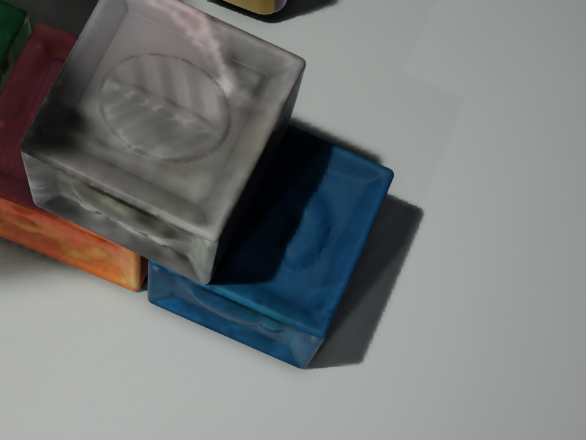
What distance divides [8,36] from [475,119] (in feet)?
0.519

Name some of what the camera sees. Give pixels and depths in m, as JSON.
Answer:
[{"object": "grey block", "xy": [120, 133], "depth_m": 0.374}]

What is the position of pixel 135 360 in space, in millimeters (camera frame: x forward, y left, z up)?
(465, 49, -43)

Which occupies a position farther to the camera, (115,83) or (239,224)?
(239,224)

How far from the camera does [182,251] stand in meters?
0.408

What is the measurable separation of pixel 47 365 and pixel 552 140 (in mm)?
181

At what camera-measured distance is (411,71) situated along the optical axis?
1.639ft

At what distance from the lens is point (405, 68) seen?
0.500 metres

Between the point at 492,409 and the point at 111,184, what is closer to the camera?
the point at 111,184

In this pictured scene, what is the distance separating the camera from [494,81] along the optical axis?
50.2cm

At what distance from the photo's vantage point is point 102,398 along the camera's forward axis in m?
0.461

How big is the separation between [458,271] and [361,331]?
0.038m

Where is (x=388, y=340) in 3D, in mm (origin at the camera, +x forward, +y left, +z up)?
(475, -30, -38)

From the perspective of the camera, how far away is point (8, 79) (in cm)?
43.0

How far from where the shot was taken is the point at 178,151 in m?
0.375

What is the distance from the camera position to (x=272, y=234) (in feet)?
1.393

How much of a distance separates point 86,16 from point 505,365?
177 mm
